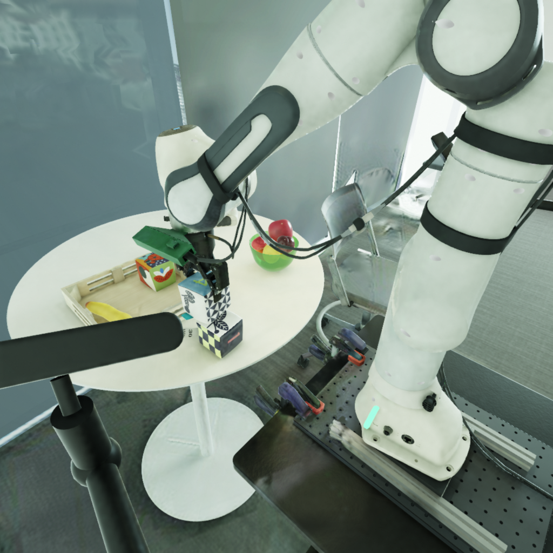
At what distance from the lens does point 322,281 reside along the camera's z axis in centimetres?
111.2

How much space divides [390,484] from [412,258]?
449mm

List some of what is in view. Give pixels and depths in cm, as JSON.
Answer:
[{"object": "patterned toy cube", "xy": [199, 304], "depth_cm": 78.0}]

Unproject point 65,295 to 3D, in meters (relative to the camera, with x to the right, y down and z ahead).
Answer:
(-0.555, 0.050, 0.963)

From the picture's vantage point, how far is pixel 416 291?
18.91 inches

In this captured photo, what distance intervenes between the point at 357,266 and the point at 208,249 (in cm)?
135.9

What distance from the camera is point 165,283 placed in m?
1.06

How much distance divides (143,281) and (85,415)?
2.799 ft

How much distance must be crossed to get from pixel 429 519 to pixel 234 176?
2.160 feet

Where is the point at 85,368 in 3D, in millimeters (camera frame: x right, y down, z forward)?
(-131, 63, 251)

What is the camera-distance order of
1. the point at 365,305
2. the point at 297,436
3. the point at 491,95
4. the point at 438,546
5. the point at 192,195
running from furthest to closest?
the point at 365,305
the point at 297,436
the point at 438,546
the point at 192,195
the point at 491,95

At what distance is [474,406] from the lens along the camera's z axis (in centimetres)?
82.1

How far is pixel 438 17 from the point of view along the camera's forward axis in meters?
0.33

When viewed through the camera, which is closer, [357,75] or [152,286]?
[357,75]

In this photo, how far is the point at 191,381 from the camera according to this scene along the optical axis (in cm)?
79.8

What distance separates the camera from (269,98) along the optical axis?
44.0 cm

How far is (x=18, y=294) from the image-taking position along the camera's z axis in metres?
1.04

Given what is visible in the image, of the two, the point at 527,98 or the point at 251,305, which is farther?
the point at 251,305
